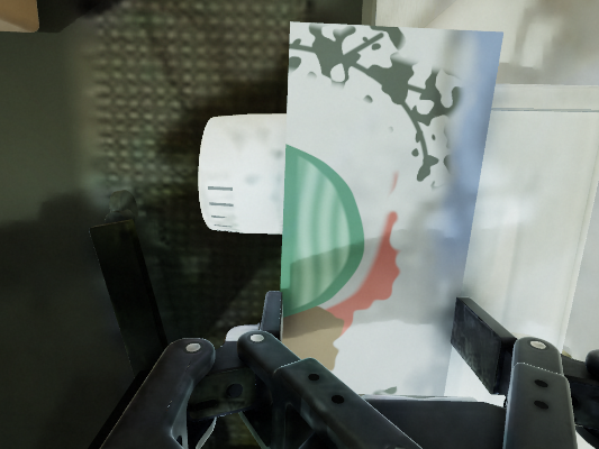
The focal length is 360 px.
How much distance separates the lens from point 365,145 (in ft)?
0.459

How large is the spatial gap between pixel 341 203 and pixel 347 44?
0.191ft

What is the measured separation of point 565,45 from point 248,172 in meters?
0.164

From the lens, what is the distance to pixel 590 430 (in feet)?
0.363

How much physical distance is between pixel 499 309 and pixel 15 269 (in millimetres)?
962

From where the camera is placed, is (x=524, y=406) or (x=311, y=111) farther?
(x=311, y=111)

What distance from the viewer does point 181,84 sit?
0.716 meters

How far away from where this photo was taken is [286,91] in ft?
2.367

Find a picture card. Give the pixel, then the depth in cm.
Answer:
[382,317], 15.7 cm

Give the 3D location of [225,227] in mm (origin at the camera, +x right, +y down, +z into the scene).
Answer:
(-36, 1, 176)

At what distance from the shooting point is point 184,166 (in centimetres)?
75.2

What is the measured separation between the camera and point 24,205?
30.19 inches

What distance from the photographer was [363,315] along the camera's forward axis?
157 mm

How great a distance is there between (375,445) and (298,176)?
96 millimetres

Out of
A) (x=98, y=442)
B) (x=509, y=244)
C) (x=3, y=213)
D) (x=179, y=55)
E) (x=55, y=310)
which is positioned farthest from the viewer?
(x=55, y=310)

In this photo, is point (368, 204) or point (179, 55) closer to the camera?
point (368, 204)

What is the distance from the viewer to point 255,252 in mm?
796

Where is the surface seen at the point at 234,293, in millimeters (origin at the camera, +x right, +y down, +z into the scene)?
(-147, 155, 817)
